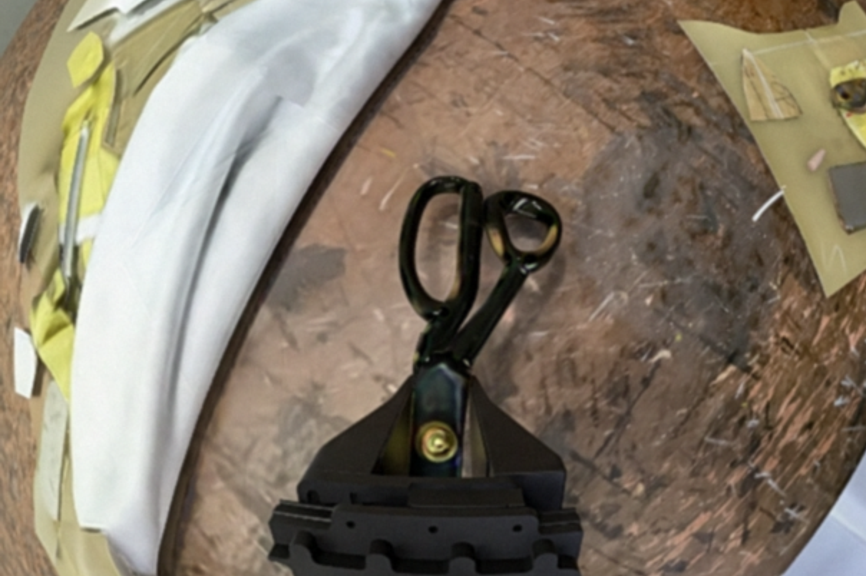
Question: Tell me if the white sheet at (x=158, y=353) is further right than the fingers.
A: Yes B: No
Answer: B

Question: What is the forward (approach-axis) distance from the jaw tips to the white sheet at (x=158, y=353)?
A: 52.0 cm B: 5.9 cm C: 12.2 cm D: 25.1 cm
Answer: B

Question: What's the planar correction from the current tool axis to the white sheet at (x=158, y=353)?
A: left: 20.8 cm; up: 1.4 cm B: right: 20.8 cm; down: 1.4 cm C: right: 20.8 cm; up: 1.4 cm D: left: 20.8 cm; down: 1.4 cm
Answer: D

